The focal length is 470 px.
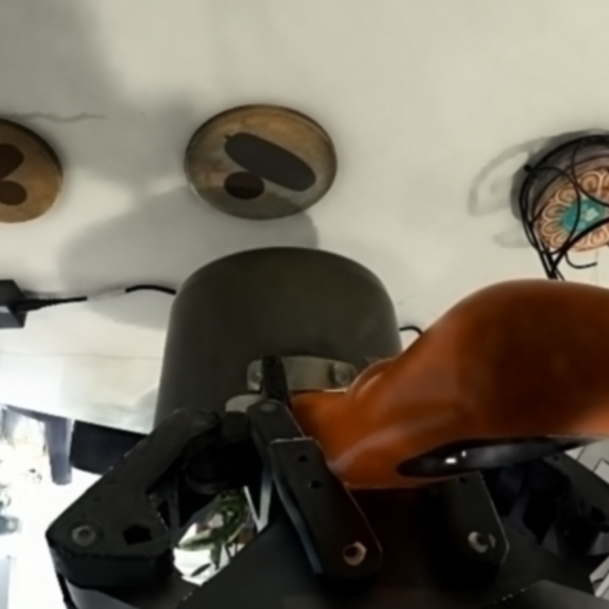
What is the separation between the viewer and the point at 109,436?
3.335 feet

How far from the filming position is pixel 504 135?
29.4 cm

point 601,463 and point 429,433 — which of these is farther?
point 601,463

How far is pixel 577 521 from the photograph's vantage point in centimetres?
8.7

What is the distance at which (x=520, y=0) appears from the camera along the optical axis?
0.208m

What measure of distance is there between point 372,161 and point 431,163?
0.043m

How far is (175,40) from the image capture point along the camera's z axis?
225mm

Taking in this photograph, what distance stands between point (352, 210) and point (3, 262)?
12.24 inches

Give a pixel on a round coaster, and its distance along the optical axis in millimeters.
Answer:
[265,178], 313 millimeters

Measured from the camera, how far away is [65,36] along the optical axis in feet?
0.680

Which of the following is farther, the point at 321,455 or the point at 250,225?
the point at 250,225

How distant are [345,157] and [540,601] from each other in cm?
30.1

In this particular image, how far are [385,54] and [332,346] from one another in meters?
0.168

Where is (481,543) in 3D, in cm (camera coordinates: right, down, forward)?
(3.4, 4.2, 7.4)

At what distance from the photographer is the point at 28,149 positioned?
10.22 inches

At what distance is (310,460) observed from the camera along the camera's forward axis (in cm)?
9.4

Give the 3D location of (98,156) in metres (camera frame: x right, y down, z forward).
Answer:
(-0.135, -0.105, 0.287)

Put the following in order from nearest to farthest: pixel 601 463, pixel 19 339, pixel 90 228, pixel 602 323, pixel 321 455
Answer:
pixel 602 323 → pixel 321 455 → pixel 90 228 → pixel 19 339 → pixel 601 463
